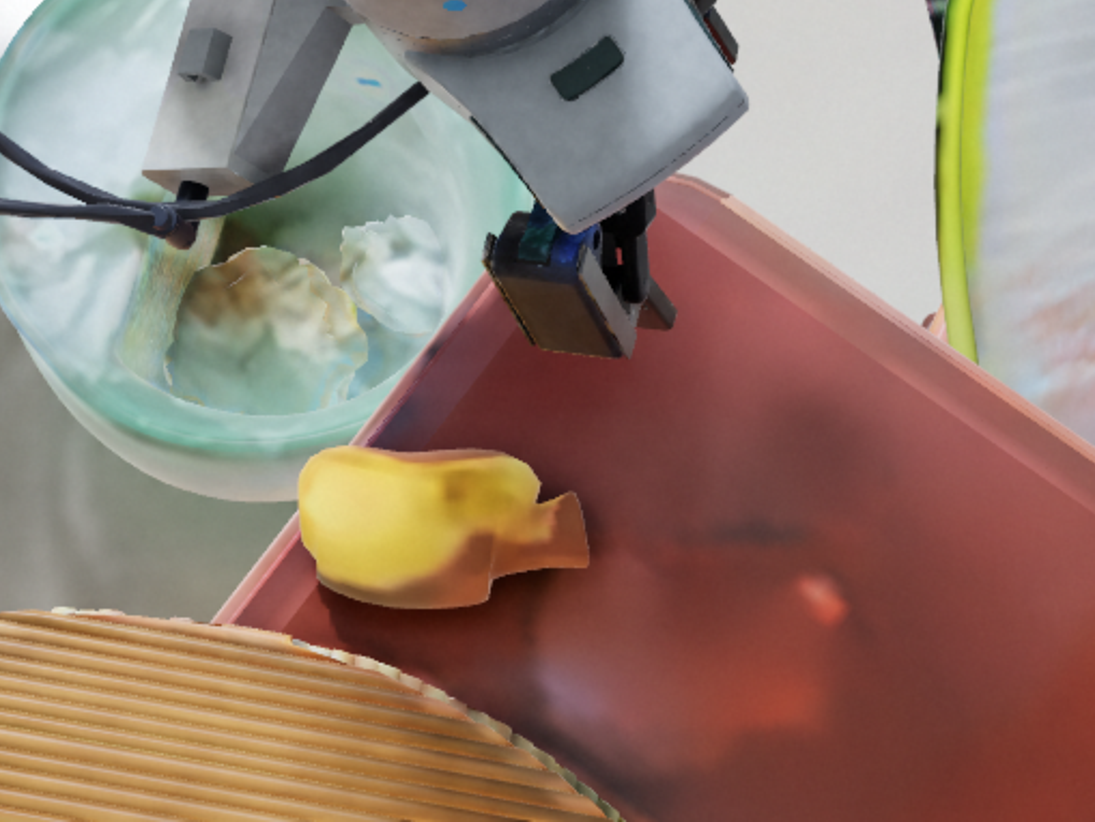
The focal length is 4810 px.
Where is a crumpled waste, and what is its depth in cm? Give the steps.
Location: (289, 330)
Opposite edges: (165, 355), (440, 293)
Apparent span = √((440 − 165)² + (355 − 293)²) = 282 px
Actual span ≈ 13.6 cm
Distance from the camera = focal length × actual span / apparent span = 4810 × 13.6 / 282 = 232.0 cm
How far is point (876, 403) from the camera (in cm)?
162.2
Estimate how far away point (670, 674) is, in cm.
159.4
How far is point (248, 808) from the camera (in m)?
1.562
